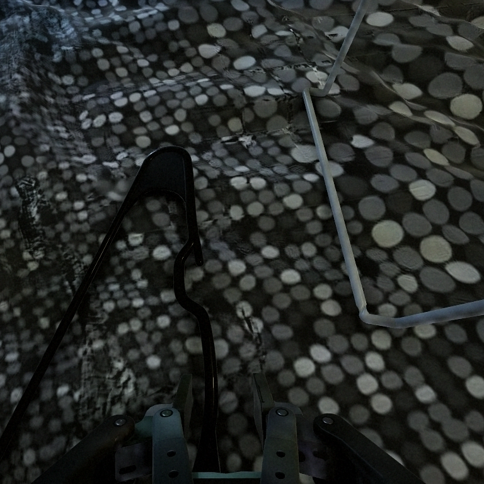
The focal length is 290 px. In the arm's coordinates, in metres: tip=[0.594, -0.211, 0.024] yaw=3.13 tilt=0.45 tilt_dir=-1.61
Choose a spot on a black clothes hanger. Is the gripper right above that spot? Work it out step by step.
Black clothes hanger: at (169, 174)
Spot straight below the gripper: (223, 388)
Error right in the picture: about -0.043 m
Error up in the picture: about 0.154 m
Picture right, in the arm's axes = (cos(yaw), sin(yaw)) = (cos(3.13), sin(3.13)) = (-1.000, 0.012)
Picture up, in the arm's axes = (-sin(yaw), cos(yaw)) = (-0.012, -1.000)
Move = error right * picture right + error up * picture up = -0.043 * (-1.000, 0.012) + 0.154 * (-0.012, -1.000) = (0.041, -0.155) m
Target = tip + move = (0.594, -0.211) + (0.041, -0.155) = (0.635, -0.366) m
Length of the move = sqrt(0.041^2 + (-0.155)^2) = 0.160 m
Lined up (within 0.02 m)? 0.160 >= 0.02, so no
